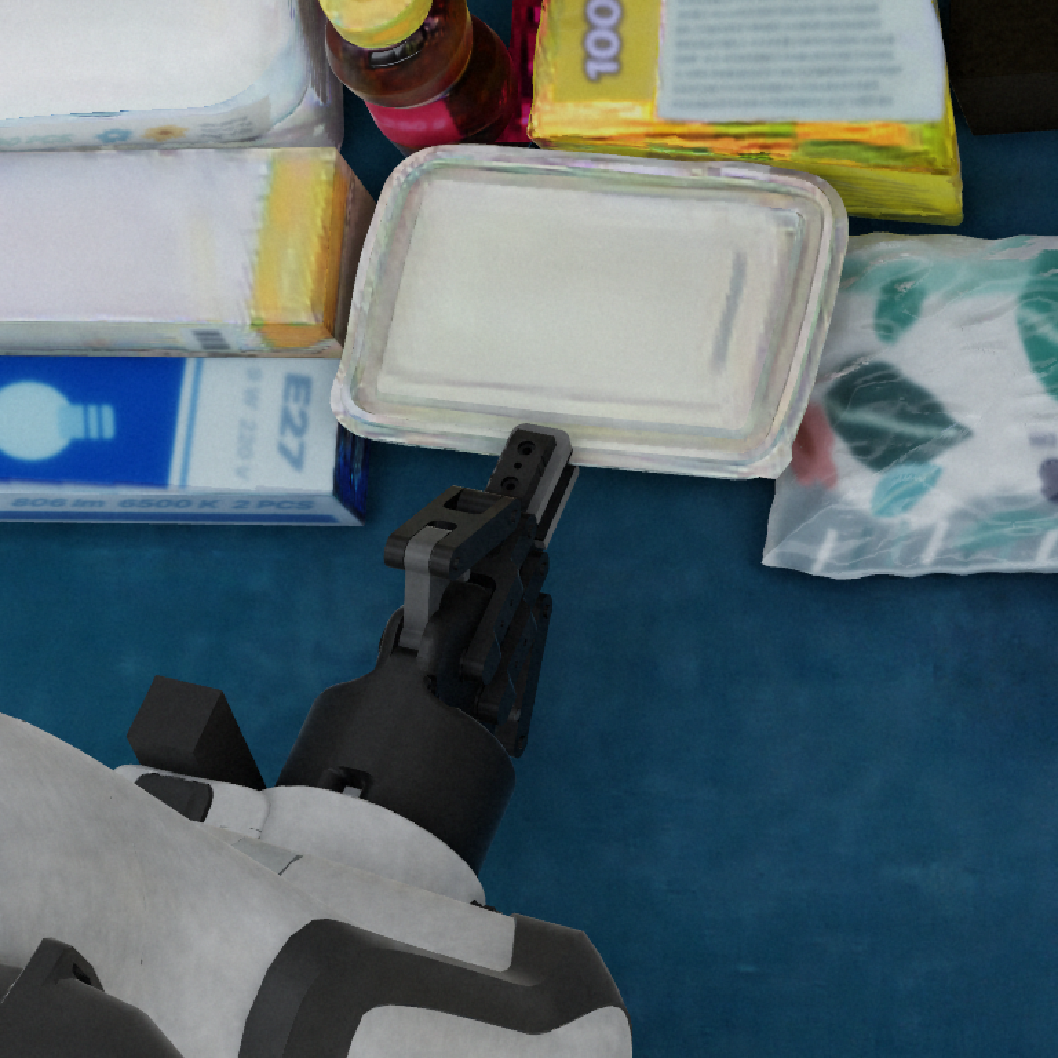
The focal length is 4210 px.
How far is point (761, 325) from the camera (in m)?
1.493
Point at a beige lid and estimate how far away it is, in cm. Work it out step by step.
Position in the image: (515, 241)
Edges: (355, 283), (827, 330)
Span in pixels = sqrt((827 - 355)^2 + (330 - 283)^2) = 474 px
Actual span ≈ 17.8 cm
Depth = focal length * actual span / span in pixels = 4210 * 17.8 / 474 = 158.1 cm
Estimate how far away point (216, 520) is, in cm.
159.4
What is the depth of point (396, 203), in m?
1.554
